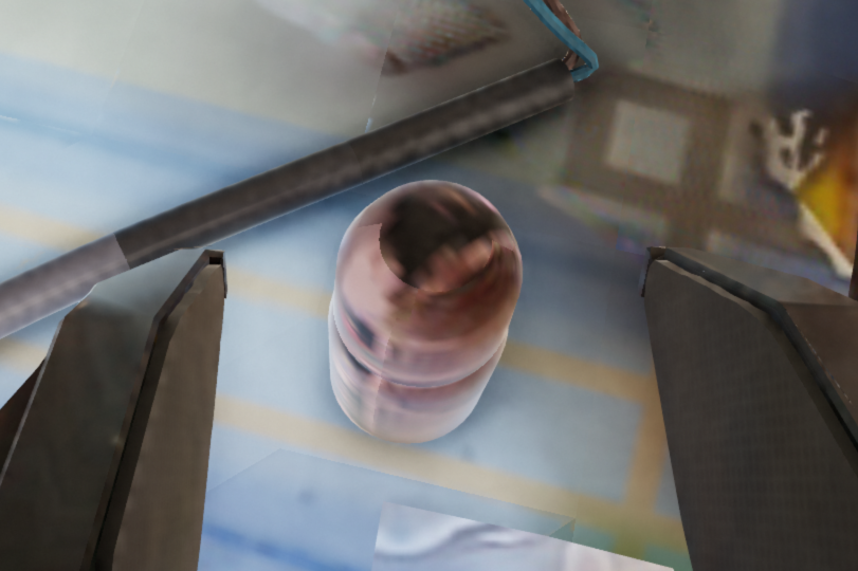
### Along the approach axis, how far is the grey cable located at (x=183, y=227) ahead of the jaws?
About 3 centimetres.

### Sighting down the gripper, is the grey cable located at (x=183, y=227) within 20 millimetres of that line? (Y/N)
N.

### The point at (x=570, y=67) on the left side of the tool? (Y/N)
N.

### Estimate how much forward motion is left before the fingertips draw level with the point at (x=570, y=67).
About 6 centimetres.

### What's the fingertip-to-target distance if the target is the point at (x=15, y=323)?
About 6 centimetres.

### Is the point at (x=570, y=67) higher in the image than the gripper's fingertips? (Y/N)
Y.

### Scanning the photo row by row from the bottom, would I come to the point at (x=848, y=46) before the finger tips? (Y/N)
N.

